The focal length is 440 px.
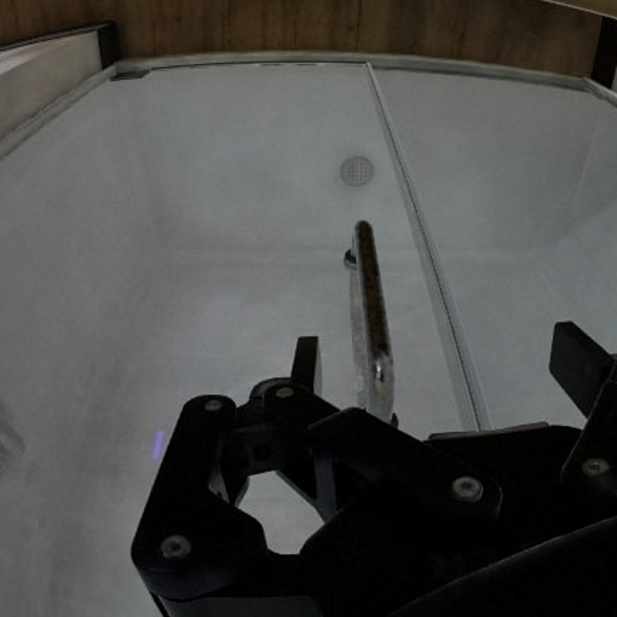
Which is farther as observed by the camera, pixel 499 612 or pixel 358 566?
pixel 358 566

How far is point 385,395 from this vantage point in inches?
11.52

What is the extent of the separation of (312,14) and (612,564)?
1340 millimetres

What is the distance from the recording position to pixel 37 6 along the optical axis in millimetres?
1010

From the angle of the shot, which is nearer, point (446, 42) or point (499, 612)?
point (499, 612)

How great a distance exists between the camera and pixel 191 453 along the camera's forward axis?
9.0cm

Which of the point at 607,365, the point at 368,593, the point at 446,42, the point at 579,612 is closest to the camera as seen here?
the point at 579,612

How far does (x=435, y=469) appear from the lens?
0.075 m

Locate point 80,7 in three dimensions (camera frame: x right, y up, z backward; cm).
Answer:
(-74.7, 89.2, -102.9)

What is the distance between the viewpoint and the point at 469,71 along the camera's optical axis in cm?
111.0

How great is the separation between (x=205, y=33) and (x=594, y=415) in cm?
137.0

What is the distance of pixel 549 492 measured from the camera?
0.234 ft

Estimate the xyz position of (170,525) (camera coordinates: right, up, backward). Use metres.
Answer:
(-0.025, -0.038, -0.070)

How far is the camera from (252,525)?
70 mm

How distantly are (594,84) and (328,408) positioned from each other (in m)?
1.477

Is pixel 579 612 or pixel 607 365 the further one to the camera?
pixel 607 365

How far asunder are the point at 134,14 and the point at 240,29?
1.119 feet

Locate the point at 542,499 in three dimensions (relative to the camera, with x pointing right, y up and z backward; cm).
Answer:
(4.2, -3.7, -7.0)

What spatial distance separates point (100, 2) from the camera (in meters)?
1.022

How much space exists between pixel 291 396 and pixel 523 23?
1.410m

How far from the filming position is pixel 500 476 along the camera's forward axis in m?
0.079

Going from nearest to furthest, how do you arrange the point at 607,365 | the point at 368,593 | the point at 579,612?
the point at 579,612 < the point at 368,593 < the point at 607,365

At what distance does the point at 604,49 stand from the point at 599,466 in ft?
4.964
